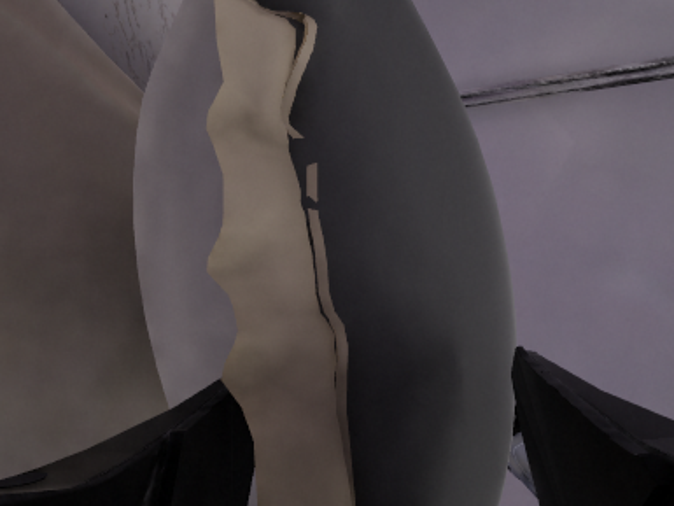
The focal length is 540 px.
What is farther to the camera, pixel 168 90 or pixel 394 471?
pixel 168 90

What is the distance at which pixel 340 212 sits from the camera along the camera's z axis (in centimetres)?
13.9

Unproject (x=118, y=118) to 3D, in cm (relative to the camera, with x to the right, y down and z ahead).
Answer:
(-15.7, -9.7, 40.2)

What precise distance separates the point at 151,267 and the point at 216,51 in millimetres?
97

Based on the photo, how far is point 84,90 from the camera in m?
0.38

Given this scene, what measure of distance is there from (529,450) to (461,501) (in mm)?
28

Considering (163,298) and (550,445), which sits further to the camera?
(163,298)

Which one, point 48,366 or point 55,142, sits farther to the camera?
point 55,142

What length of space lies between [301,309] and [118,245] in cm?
27.0

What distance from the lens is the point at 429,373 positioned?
0.14m

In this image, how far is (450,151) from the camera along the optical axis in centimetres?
19.3

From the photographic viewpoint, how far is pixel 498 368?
0.17 m

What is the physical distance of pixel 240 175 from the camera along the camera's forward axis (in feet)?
0.42

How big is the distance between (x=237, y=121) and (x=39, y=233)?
0.755 ft

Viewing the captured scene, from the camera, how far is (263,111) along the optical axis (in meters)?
0.14

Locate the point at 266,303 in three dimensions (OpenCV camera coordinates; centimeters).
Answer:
(-1.6, 1.2, 12.4)

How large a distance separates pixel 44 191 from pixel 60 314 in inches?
2.82

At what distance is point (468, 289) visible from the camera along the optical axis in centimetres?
17.1

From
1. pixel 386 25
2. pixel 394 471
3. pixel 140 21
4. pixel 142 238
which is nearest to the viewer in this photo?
pixel 394 471

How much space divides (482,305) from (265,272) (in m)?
0.08

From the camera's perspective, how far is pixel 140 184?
25.6 centimetres

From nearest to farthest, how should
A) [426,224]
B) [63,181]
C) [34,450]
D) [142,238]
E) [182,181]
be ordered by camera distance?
[426,224] < [182,181] < [142,238] < [34,450] < [63,181]

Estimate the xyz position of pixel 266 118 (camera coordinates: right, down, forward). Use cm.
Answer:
(-1.7, -3.4, 13.7)
